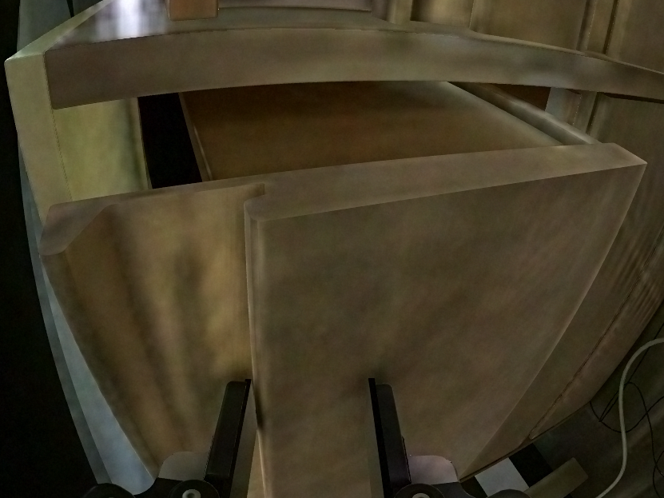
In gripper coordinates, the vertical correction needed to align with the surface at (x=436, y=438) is 0.068 m down.
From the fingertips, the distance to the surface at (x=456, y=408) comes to 0.082 m.
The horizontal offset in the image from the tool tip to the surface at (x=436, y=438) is 0.060 m to the right.
